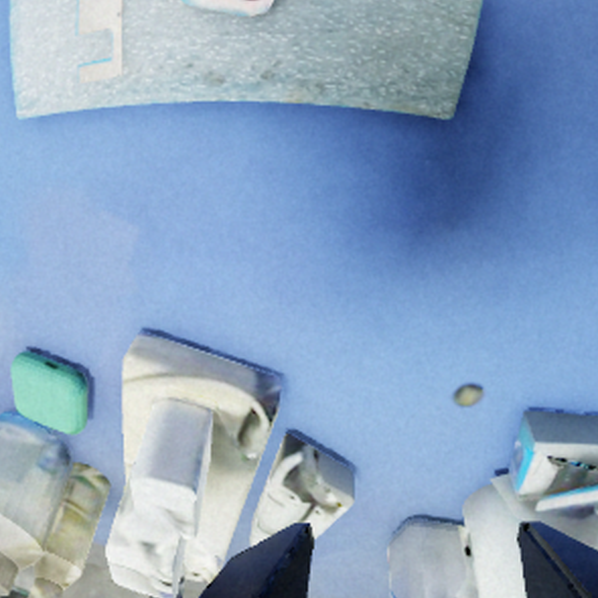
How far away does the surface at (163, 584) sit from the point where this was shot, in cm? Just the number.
16.8
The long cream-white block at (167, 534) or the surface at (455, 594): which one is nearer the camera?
long cream-white block at (167, 534)
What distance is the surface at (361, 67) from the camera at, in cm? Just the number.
14.8
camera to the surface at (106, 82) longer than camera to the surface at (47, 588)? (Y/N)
N
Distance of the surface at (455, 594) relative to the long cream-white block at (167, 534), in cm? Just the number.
18.9
